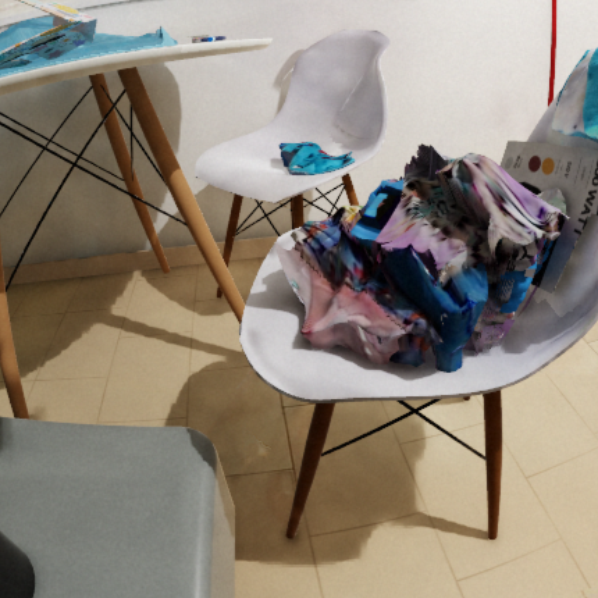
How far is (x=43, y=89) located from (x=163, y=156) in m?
0.776

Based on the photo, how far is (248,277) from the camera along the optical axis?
1.494 meters

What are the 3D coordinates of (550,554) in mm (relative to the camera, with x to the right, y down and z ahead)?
(453, 491, 618)

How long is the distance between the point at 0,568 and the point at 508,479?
0.875 meters

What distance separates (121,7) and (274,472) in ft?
4.484

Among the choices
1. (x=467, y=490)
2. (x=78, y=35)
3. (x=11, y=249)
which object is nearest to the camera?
(x=78, y=35)

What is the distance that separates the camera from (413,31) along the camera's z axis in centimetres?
122.9

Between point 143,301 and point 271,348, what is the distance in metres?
1.009

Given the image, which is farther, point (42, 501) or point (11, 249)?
point (11, 249)

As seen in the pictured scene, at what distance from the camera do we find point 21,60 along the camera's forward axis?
0.632m

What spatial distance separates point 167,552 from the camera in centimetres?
45.2

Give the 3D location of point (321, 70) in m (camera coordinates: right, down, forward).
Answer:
(0.066, -0.698, 1.195)

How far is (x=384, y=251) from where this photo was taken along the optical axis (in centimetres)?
47.4

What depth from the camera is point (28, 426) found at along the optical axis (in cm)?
60.0

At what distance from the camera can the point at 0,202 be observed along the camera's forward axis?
4.356 ft

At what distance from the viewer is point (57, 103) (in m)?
1.186

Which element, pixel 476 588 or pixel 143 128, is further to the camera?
pixel 143 128
